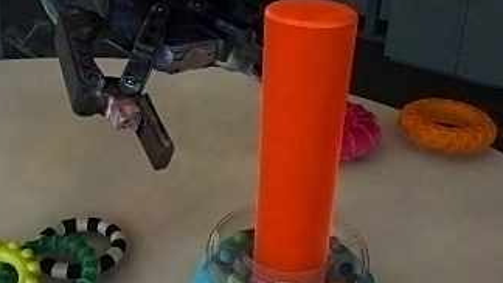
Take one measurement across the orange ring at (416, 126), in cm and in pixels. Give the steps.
Physical size ~ 8.8 cm
Edge pixels: (399, 114), (495, 138)
Size in pixels = sqrt((495 - 399)**2 + (138 - 114)**2) = 99 px
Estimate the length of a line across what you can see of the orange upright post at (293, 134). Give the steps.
Physical size ~ 3.6 cm
Edge pixels: (261, 133), (341, 137)
Size in pixels = sqrt((341 - 261)**2 + (137 - 133)**2) = 80 px
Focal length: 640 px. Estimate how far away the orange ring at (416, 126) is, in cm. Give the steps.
Depth = focal length * physical size / size in pixels = 640 * 8.8 / 99 = 56.9 cm
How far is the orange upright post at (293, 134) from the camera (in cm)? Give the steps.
Depth = focal length * physical size / size in pixels = 640 * 3.6 / 80 = 28.8 cm
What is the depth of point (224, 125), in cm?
61.4
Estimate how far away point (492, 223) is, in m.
0.48
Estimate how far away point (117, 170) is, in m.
0.53
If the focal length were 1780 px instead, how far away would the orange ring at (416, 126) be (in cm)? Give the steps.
Depth = focal length * physical size / size in pixels = 1780 * 8.8 / 99 = 158.2 cm
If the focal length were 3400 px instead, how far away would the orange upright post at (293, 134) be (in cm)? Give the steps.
Depth = focal length * physical size / size in pixels = 3400 * 3.6 / 80 = 153.0 cm
